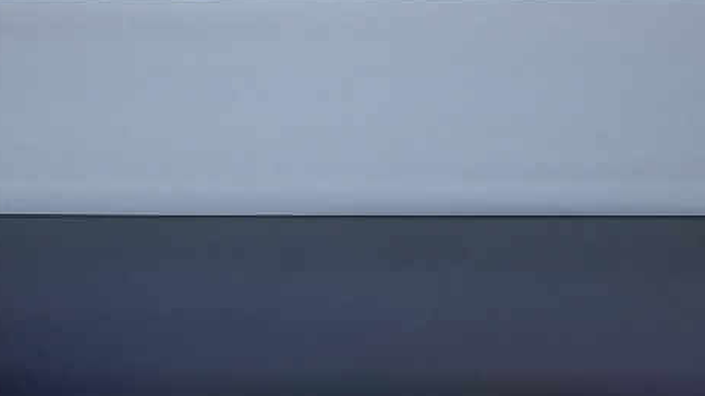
Looking at this photo, what's the depth of the surface at column 529, row 132? Roughly 1.2 meters
Camera distance of the surface at column 634, row 163? Roughly 1.2 meters
How far does the camera sit from the surface at column 244, row 88? Roughly 1.2 meters
Depth reading at the surface at column 343, row 70? Roughly 1.2 meters
What is the depth value of the surface at column 173, row 160? Roughly 1.2 meters
